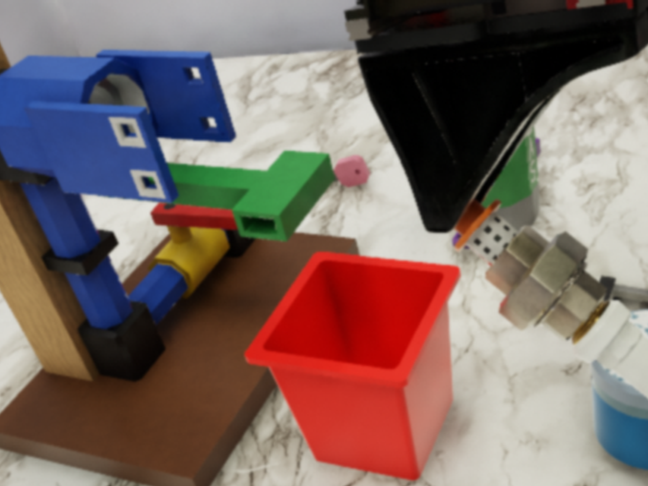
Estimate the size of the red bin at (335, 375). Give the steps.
Physical size: about 11.9 cm
Edges: (339, 465), (361, 256)
Size in the image = sqrt((361 - 339)^2 + (465 - 256)^2) = 210 px
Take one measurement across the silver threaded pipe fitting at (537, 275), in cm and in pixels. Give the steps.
Physical size: about 4.2 cm
Edges: (503, 248), (589, 317)
Size in the image = sqrt((589 - 503)^2 + (317 - 248)^2) = 110 px
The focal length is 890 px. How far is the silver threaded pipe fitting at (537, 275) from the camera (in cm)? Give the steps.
Depth = focal length * physical size / size in the image = 890 * 4.2 / 110 = 34.0 cm
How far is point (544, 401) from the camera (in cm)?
52.1
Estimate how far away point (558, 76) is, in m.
0.29
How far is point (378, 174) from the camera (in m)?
0.75
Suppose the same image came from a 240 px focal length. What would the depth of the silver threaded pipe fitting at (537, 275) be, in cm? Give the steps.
Depth = focal length * physical size / size in the image = 240 * 4.2 / 110 = 9.2 cm
